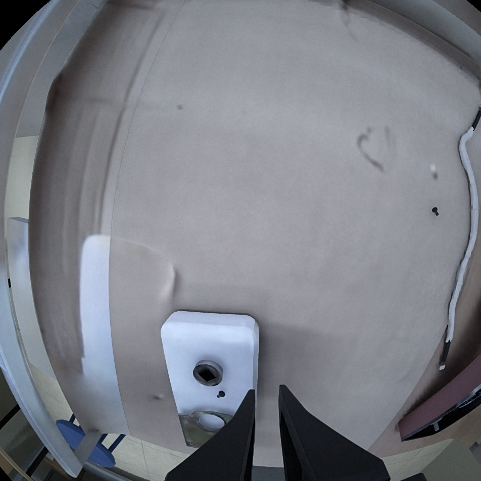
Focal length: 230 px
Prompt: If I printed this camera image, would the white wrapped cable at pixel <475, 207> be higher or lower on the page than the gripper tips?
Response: Higher.

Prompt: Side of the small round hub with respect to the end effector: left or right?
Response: Left.

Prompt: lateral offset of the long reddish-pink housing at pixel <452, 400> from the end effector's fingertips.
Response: 7.3 inches to the right.

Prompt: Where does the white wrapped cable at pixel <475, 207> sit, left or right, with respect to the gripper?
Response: Right.

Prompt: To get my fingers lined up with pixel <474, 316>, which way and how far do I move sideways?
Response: 8.9 inches to the right.

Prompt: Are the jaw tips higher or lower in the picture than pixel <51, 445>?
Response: Higher.

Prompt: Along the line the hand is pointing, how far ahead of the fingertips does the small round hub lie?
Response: Roughly 1.1 inches.

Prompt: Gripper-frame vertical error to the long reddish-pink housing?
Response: 2.7 inches down.

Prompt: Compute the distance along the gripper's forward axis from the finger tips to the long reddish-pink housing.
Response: Roughly 0.5 inches.

